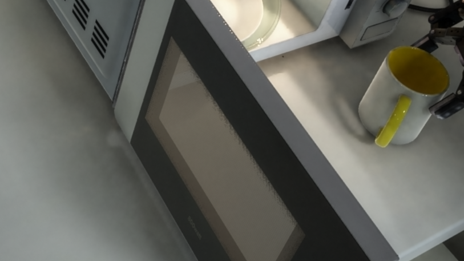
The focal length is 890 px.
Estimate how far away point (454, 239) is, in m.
1.23
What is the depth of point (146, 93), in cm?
94.6
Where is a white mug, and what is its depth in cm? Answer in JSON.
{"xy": [399, 113], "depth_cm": 104.5}
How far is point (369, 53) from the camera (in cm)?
123.3
